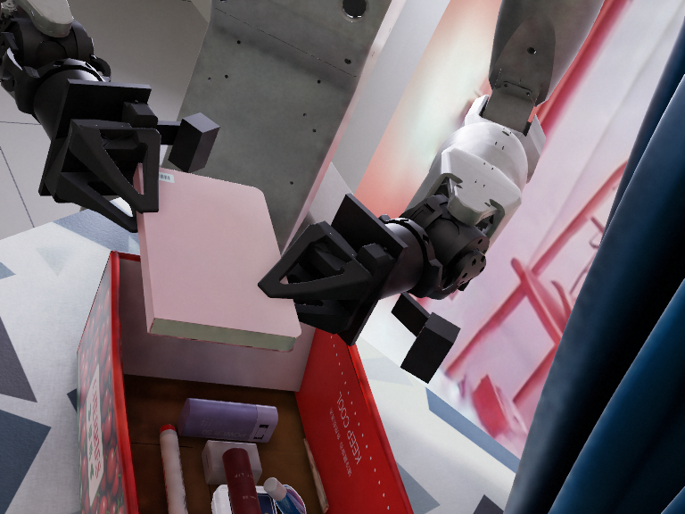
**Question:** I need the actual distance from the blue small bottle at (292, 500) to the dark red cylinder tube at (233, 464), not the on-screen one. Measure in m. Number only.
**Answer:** 0.060

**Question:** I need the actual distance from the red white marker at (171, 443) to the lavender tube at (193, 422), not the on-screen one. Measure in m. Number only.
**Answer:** 0.028

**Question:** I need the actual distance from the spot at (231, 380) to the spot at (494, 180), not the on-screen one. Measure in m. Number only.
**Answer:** 0.311

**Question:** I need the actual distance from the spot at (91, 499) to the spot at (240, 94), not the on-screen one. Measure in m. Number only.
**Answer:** 0.540

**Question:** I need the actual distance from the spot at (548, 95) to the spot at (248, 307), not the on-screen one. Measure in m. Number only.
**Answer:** 0.667

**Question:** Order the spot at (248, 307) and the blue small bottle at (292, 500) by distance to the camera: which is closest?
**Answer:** spot at (248, 307)

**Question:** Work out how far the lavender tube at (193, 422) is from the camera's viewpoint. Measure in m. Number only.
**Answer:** 0.789

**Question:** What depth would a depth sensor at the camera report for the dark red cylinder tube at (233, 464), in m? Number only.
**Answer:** 0.743

